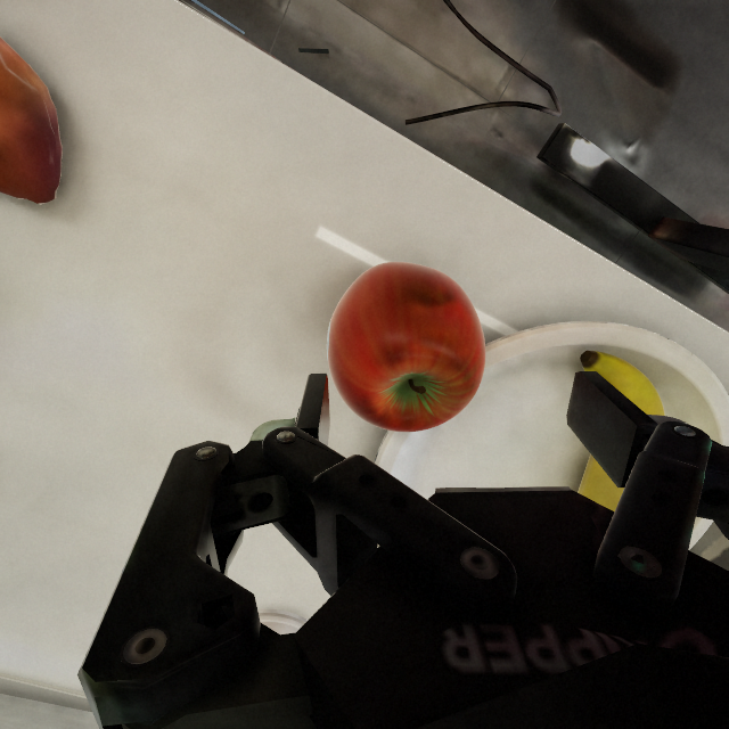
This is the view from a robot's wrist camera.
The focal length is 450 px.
[request] How far does the camera sit from the red apple @ 426,366?
[reply] 172 mm
[request] Estimate, in the real 3D scene, the distance from pixel 726,328 to the red apple @ 426,366.
[reply] 1404 mm
[request] Pixel 574,41 is how far from the camera?
[reply] 928 mm
[request] Along the viewing direction, how far away is pixel 726,328?
[reply] 1205 mm
[request] Quick one: depth of pixel 152,669?
[reply] 61 mm
[request] Check if pixel 103,415 is closer to camera than pixel 533,598.
[reply] no
[request] i need the depth for pixel 595,374
[reply] 151 mm
[request] does pixel 677,228 sit further than 460 mm away from the lens
[reply] yes
